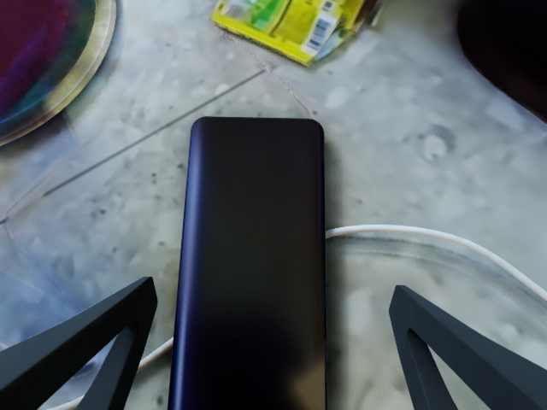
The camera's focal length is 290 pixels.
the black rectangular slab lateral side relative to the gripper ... Left
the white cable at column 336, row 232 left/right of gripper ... Right
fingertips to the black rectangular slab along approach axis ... 2 centimetres
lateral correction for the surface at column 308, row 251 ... Right
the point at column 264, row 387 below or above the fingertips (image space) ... Below
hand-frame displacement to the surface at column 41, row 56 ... 12 centimetres left, 8 centimetres up, 8 centimetres forward
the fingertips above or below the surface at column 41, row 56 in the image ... Below
